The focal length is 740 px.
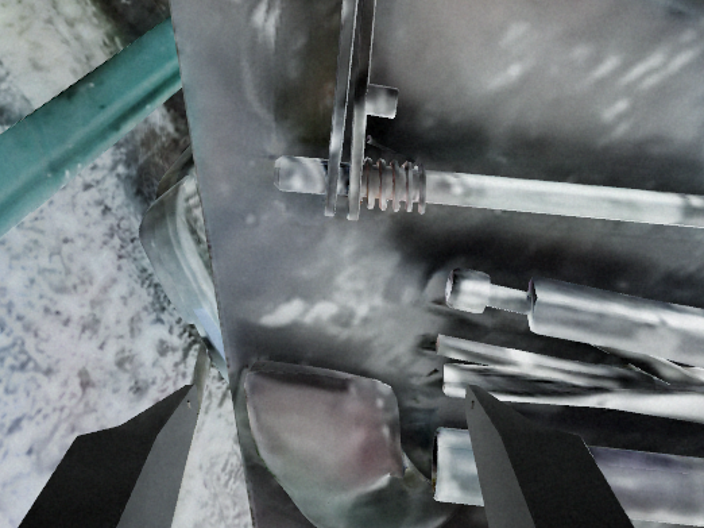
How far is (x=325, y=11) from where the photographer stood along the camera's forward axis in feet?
0.760

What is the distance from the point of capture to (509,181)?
23.9cm

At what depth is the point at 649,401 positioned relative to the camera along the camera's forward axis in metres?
0.275

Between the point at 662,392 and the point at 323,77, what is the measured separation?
16.6 centimetres

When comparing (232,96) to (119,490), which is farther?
(232,96)

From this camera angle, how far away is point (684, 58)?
0.230 meters

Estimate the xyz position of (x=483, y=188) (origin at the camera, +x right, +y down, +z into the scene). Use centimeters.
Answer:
(4.2, -2.4, 23.7)

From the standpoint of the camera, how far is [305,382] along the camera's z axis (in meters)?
0.290

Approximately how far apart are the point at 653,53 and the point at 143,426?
191 millimetres

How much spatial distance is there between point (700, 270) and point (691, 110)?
2.38 inches

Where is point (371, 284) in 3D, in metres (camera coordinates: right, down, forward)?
(0.007, 0.008, 0.279)

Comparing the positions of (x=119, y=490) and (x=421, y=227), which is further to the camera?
(x=421, y=227)

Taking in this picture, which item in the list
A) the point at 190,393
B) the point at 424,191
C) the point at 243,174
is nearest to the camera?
the point at 190,393

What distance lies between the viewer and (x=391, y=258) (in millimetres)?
273

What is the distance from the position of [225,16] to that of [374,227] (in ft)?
0.287

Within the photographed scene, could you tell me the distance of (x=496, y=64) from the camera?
0.235 metres

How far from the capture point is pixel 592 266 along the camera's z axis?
268 millimetres
